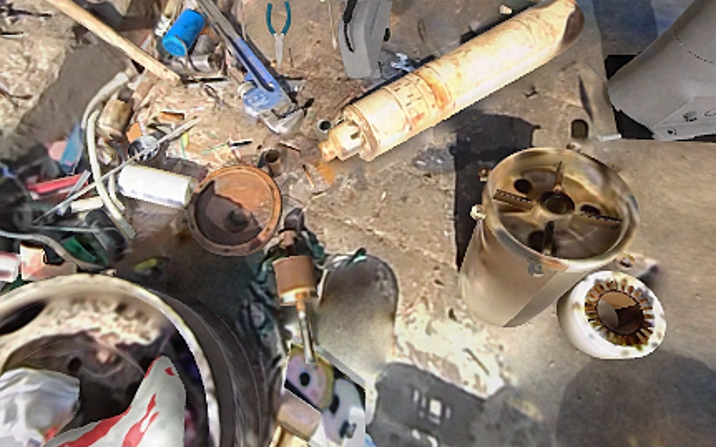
Operator: how far is it the rusty round cap at (228, 206) to the spot at (255, 57)
(Unit: millimeters) Reply in plain English.
Robot: The distance is about 317 mm.
Operator: how far is it the stator core ring at (613, 298) to the blue pipe wrench at (263, 100)
(Unit: millimeters) Reply in plain English.
Robot: The distance is about 654 mm.
Operator: how far is it the spot at (98, 349) to the metal motor housing at (565, 220)
(Unit: millimeters) Reply in plain English.
Robot: The distance is about 584 mm.
Operator: how far is it the spot at (112, 316) to the spot at (251, 427)
(Unit: millimeters) Reply in plain English.
Robot: The distance is about 238 mm.
